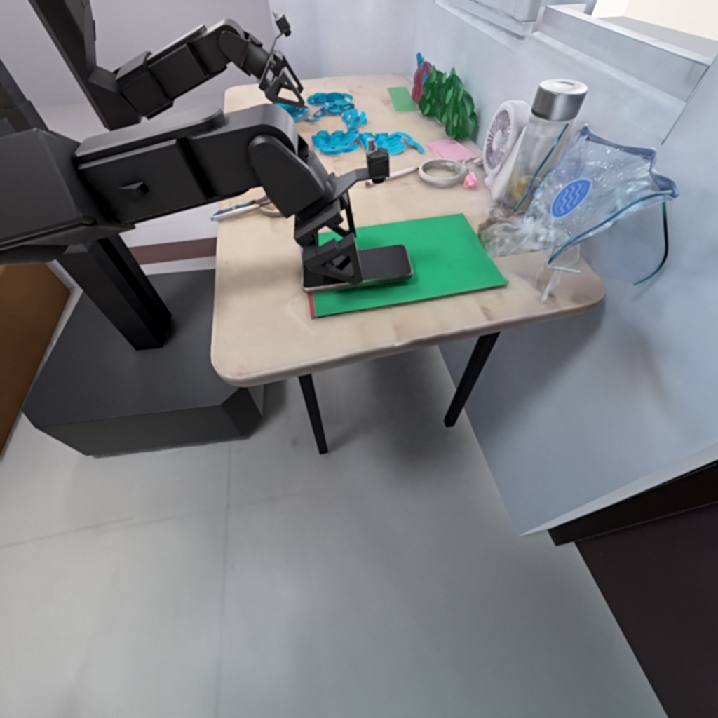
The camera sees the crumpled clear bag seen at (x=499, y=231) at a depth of 54.1 centimetres.
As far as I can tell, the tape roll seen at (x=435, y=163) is 73.0 centimetres from the camera.
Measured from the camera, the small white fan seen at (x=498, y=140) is 65.1 centimetres away.
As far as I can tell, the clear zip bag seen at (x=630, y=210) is 36.6 centimetres from the camera.
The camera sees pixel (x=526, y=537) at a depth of 93.6 centimetres.
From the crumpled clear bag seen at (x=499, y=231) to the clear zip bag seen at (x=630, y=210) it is 19.4 centimetres.
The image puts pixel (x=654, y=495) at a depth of 60.0 centimetres.
